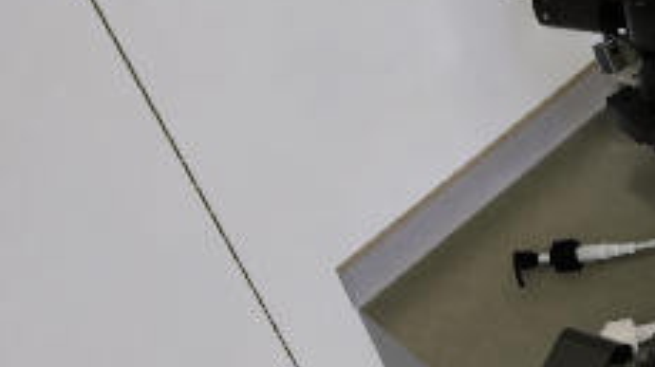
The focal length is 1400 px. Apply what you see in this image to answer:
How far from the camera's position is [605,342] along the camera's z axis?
663mm

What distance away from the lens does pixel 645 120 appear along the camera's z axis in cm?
107.6

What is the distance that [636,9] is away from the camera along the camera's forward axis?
103.0 cm

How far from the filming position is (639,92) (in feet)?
3.629

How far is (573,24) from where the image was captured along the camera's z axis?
42.46 inches
